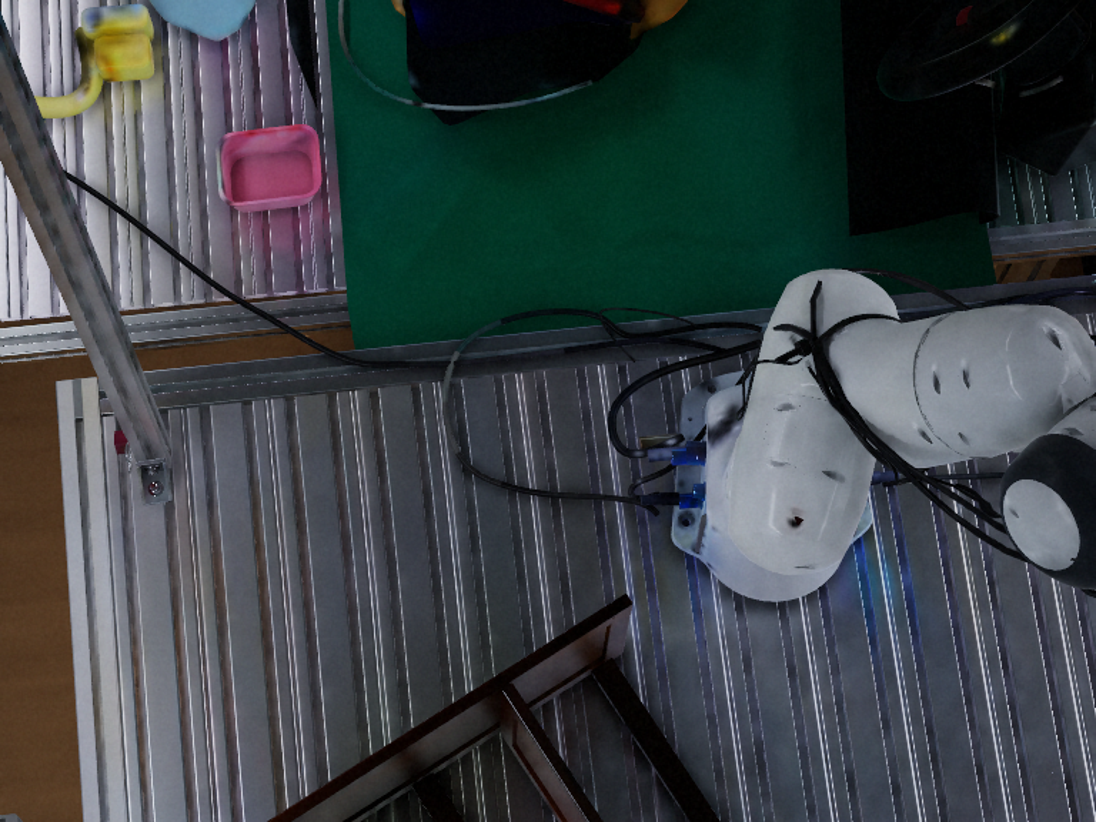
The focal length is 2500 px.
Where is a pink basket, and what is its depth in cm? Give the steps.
Location: (249, 177)
Edge pixels: (217, 175), (320, 162)
Span in the image = √((320 − 217)² + (175 − 162)²) = 104 px
Physical span ≈ 10.2 cm
Distance from the camera = focal length × physical span / span in the image = 2500 × 10.2 / 104 = 245.2 cm
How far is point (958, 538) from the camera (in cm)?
235.9
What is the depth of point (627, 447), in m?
2.380
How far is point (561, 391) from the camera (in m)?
2.395
